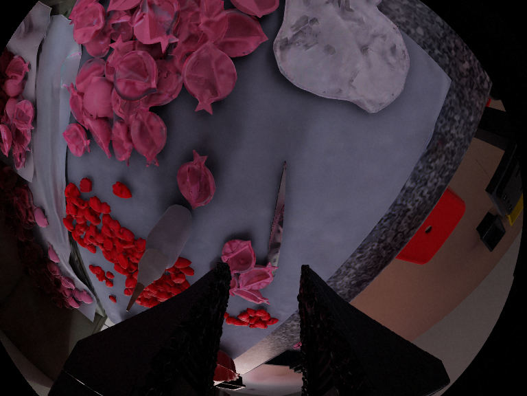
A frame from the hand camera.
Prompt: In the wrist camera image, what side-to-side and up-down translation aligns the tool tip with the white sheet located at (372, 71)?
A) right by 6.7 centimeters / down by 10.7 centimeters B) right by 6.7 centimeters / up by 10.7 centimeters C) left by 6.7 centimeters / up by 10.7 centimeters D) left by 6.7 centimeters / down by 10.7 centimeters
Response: B

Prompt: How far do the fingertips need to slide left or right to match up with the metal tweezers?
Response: right by 0.6 centimeters

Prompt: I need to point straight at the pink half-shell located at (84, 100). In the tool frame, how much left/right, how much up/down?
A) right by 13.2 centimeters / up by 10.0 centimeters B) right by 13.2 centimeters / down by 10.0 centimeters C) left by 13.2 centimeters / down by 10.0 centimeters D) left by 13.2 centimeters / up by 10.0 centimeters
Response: D

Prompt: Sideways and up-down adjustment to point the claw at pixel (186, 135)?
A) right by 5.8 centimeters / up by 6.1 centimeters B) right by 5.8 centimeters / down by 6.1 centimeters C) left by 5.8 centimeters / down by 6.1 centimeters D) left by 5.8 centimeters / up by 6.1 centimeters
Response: D

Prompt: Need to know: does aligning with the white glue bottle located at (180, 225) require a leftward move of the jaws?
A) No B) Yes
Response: B

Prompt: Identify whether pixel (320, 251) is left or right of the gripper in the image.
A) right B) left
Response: A

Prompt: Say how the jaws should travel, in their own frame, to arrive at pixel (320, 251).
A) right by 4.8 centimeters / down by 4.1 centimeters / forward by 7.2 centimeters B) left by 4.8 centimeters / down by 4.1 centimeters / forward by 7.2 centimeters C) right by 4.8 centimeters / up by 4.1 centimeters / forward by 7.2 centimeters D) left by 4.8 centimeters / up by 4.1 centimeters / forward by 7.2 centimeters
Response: A

